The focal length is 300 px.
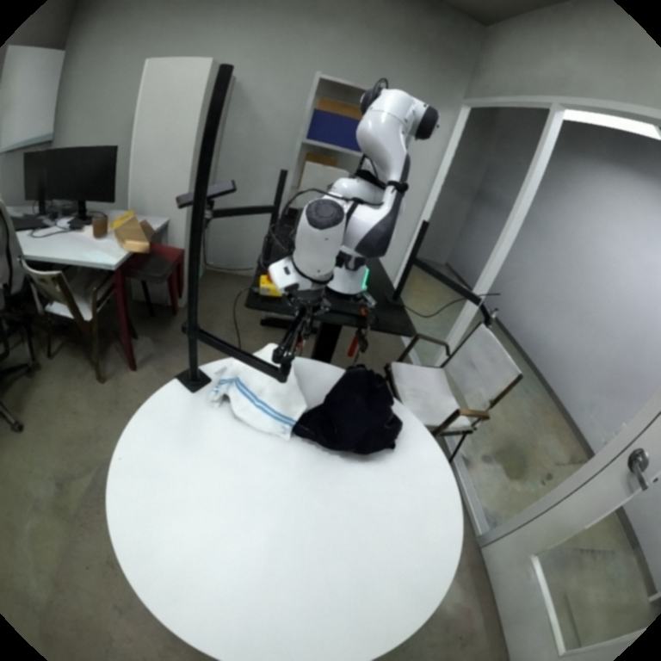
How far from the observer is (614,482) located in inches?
25.07

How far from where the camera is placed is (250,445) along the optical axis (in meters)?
0.68

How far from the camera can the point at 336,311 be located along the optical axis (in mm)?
1002

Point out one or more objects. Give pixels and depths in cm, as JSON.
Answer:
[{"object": "black garment", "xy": [352, 429], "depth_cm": 70.5}, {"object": "yellow emergency stop box", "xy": [267, 292], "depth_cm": 93.5}, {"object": "white towel", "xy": [282, 403], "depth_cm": 77.9}, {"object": "white chair", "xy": [432, 395], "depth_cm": 148.9}]

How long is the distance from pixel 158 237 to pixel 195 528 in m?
1.87

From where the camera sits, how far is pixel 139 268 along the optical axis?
1.33m

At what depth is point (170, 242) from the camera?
5.844 ft

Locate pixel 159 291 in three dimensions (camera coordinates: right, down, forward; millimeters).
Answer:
(-1282, -294, 1988)

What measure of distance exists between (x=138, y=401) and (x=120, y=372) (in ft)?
0.88

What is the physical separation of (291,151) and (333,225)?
6.930 ft

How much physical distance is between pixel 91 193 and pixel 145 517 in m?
1.74

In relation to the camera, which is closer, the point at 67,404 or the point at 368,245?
the point at 368,245

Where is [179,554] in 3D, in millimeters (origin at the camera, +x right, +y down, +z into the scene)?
(-293, 435, 415)

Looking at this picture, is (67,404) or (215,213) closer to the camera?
(215,213)

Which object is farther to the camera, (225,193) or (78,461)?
(78,461)

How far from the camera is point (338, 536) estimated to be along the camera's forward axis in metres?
0.55

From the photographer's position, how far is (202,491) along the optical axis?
1.790ft

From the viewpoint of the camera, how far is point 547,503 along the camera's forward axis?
0.90m
